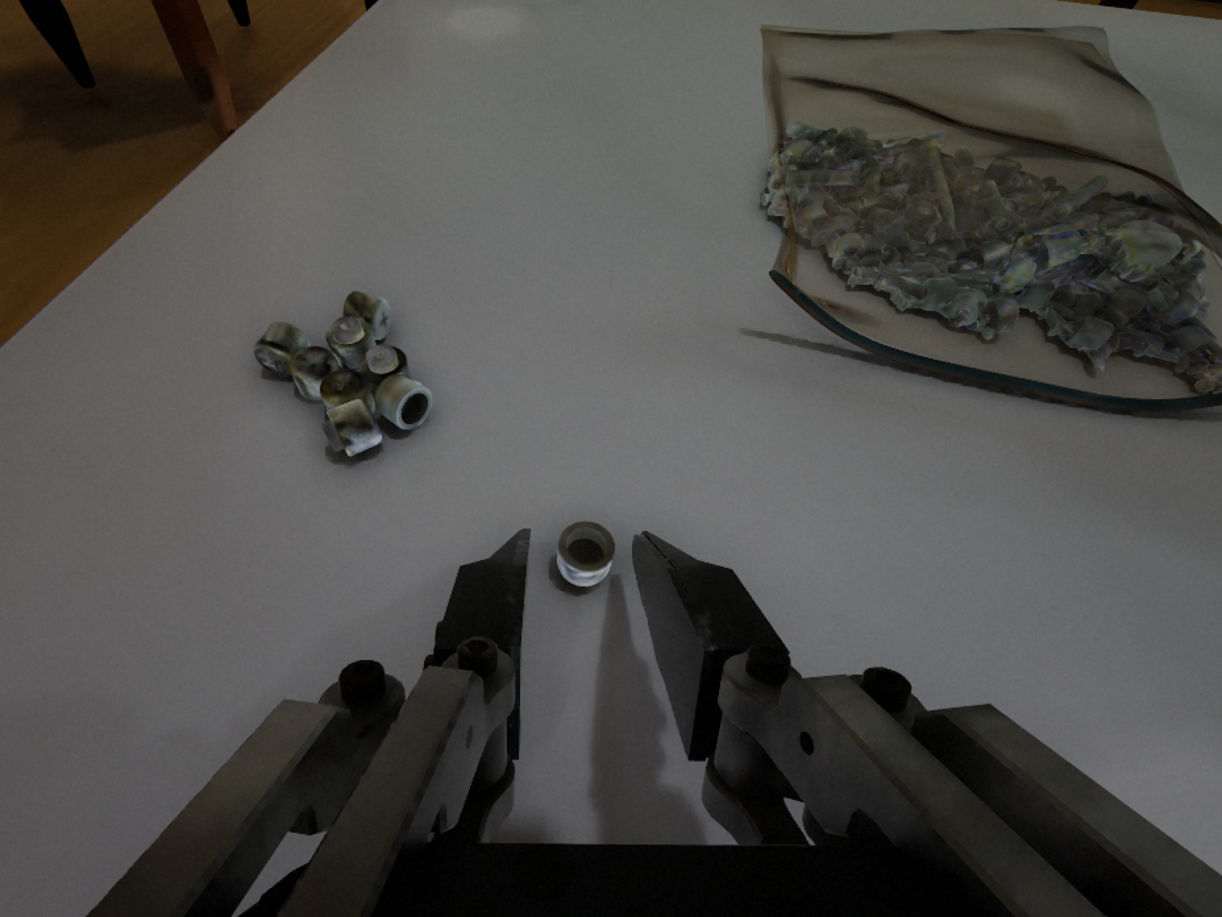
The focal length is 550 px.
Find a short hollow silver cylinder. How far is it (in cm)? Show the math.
Position in the image: (589, 547)
Endpoints: (585, 521), (585, 586)
Apparent size = 586 - 521 = 65 px
Actual size: about 1.7 cm
Distance from the camera = focal length * actual size / apparent size = 550 * 1.7 / 65 = 14.4 cm
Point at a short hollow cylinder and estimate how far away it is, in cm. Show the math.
Position in the image: (397, 401)
Endpoints: (379, 383), (426, 417)
Apparent size = sqrt((426 - 379)^2 + (417 - 383)^2) = 58 px
Actual size: about 1.8 cm
Distance from the camera = focal length * actual size / apparent size = 550 * 1.8 / 58 = 17.1 cm
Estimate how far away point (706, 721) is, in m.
0.082
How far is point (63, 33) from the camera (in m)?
1.165
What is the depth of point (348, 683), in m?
0.062
